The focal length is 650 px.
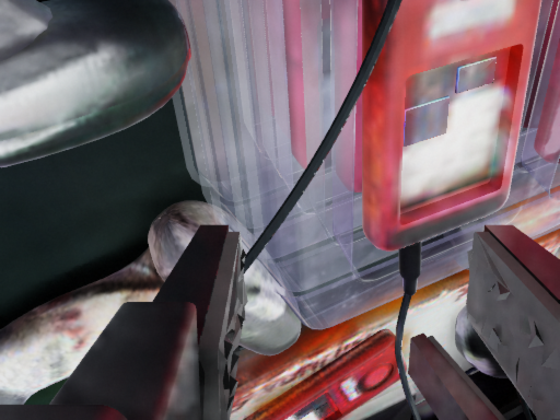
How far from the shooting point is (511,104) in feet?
0.619

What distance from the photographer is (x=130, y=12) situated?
182 millimetres

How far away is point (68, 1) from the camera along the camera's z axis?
0.189 m

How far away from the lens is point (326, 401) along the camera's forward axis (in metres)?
0.396

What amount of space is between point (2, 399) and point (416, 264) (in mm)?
179

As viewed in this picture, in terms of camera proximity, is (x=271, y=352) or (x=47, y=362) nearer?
(x=47, y=362)

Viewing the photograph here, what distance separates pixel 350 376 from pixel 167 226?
0.602 feet

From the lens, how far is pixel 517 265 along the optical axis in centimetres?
8.7

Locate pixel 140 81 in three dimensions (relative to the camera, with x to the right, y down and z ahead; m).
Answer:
(-0.039, -0.036, 0.180)

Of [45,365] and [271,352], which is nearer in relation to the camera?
[45,365]

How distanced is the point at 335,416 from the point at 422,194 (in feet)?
0.819

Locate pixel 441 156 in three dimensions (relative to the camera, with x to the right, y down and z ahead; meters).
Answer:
(0.048, -0.016, 0.193)

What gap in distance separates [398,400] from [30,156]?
33.7cm

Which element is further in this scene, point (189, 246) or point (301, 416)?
point (301, 416)

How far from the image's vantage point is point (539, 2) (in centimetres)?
17.1

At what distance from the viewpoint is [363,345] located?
0.382 meters

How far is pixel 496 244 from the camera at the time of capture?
0.095 meters
